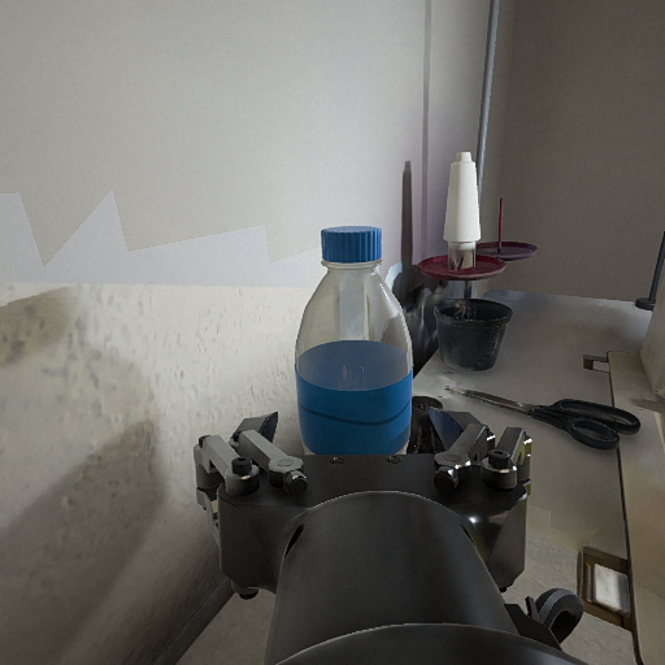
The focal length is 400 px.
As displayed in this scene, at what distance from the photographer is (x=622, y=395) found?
468 millimetres

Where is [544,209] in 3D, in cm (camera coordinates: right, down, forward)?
(95.7, -55.3, 178.3)

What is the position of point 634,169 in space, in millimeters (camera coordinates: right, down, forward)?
(1205, -650, 1580)

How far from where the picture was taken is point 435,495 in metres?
0.114

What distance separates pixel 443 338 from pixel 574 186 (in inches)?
62.53

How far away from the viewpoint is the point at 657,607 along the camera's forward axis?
0.791 ft

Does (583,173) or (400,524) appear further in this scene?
(583,173)

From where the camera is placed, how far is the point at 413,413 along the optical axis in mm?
341

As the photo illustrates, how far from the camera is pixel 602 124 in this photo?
1.586 m

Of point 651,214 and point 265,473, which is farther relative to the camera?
point 651,214

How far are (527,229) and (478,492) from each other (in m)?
2.004

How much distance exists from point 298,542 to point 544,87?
2082mm

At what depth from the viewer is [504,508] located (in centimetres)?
10.8

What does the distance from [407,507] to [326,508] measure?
19 millimetres

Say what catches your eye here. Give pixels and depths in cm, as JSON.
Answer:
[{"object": "clear water bottle", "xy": [348, 303], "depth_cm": 18.7}, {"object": "black plastic pot", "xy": [468, 348], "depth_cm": 52.2}, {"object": "white thread cone", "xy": [464, 179], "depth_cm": 53.4}, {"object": "black handled scissors", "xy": [566, 424], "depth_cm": 40.0}]

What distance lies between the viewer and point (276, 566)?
10.0 cm

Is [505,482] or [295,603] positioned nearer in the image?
[295,603]

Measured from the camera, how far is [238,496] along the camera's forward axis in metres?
0.115
